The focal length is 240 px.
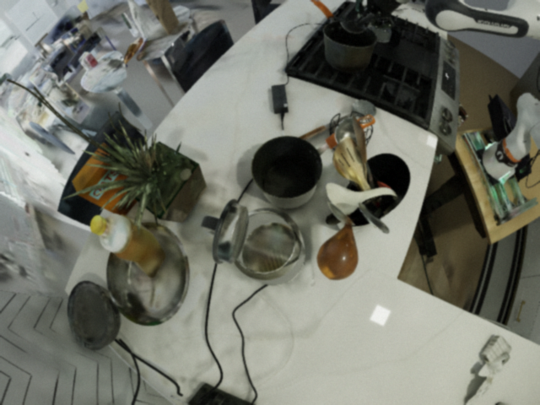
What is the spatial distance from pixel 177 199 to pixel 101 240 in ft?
0.696

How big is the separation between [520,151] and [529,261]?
49.78 inches

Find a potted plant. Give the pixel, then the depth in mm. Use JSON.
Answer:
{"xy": [153, 185], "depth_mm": 511}

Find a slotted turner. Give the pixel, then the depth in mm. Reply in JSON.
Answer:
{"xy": [344, 170], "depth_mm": 439}

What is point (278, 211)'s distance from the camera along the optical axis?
43.7cm

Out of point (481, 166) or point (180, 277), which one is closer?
point (180, 277)

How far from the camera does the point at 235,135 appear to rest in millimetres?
756

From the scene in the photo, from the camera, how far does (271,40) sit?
92.0 cm

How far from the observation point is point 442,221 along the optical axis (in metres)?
1.436

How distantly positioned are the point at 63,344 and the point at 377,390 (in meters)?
0.853

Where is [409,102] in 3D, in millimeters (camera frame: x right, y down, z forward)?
(514, -368, 743)

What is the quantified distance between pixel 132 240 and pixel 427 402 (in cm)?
89.0

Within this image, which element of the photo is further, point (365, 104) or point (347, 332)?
point (365, 104)

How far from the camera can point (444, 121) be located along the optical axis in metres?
0.672

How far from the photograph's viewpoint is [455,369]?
16.96 inches

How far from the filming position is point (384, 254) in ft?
1.901

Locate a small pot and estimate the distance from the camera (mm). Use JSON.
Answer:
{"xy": [301, 167], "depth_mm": 686}

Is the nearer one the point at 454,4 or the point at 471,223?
the point at 454,4

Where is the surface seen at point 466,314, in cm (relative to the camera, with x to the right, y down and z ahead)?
(55.8, 31.8, 48.2)

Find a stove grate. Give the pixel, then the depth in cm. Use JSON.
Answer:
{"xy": [415, 116], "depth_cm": 68.4}

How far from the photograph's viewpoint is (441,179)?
5.044 ft

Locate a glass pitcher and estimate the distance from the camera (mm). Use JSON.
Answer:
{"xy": [267, 245], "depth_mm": 572}
